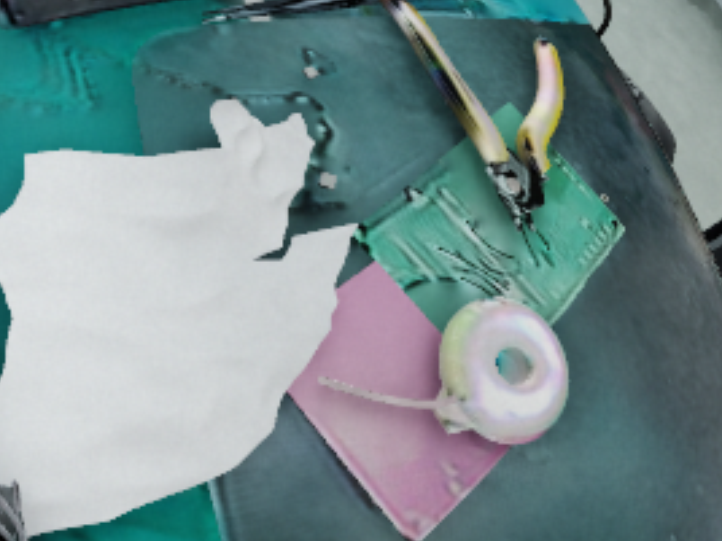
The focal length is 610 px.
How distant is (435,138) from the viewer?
0.244 metres

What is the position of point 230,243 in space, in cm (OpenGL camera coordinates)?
(-4.1, 0.8, -18.8)

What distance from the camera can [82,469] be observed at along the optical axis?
15.3 cm

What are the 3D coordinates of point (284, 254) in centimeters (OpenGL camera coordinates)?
(-2.6, 0.5, -20.3)

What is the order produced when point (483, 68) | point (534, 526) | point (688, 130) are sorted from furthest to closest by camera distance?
point (688, 130)
point (483, 68)
point (534, 526)

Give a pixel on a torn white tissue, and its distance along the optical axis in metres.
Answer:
(165, 388), 0.163 metres

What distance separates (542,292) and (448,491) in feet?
0.279

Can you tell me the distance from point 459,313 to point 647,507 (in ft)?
0.372

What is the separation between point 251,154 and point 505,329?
103mm

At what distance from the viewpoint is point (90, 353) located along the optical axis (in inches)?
6.33

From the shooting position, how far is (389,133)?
0.238 m

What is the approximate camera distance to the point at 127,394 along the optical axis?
0.523 ft

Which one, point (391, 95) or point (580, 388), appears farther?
point (391, 95)

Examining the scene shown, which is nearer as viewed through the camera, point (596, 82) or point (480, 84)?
point (480, 84)

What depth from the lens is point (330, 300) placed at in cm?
19.4

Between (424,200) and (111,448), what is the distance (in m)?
0.140

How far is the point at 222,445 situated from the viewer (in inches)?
6.64

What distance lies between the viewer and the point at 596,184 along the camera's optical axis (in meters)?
0.265
